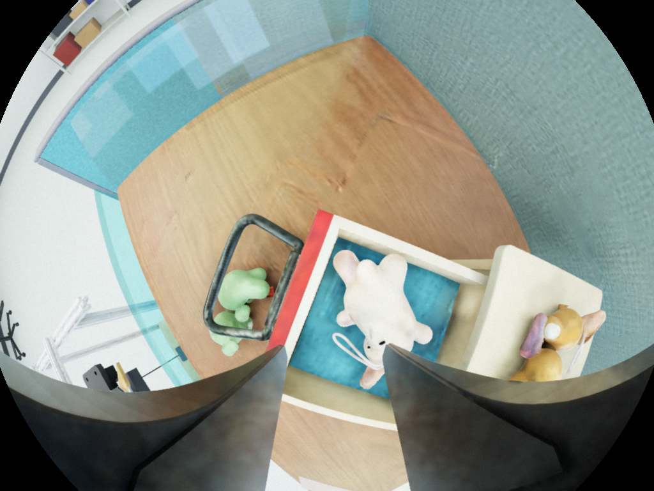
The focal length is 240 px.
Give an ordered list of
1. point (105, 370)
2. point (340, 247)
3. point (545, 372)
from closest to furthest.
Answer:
point (545, 372), point (340, 247), point (105, 370)

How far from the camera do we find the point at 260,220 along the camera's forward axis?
0.169 meters

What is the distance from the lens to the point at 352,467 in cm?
19.7

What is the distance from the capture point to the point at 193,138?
0.731ft

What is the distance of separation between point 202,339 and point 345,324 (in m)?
0.159

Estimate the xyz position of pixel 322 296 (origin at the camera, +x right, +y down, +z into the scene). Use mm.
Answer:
(-3, 36, 165)

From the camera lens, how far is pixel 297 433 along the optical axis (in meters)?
0.202

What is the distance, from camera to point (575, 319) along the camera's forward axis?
8.3cm

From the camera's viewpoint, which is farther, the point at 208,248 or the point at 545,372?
the point at 208,248

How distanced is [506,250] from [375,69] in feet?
0.795

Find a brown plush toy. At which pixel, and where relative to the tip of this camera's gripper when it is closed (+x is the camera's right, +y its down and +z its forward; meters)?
(544, 359), offset (0.117, 0.016, -0.017)

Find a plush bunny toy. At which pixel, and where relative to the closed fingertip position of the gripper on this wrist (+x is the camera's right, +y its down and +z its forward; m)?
(384, 305), offset (0.028, -0.014, 0.027)

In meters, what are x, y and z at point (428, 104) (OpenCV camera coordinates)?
(0.114, -0.158, 0.221)

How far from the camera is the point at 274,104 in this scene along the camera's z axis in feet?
0.732

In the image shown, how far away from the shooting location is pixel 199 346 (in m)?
0.209

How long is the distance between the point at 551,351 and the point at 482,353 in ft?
0.152

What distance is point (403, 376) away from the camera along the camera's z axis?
0.239ft

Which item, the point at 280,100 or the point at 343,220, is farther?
the point at 280,100

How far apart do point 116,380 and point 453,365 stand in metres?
0.391
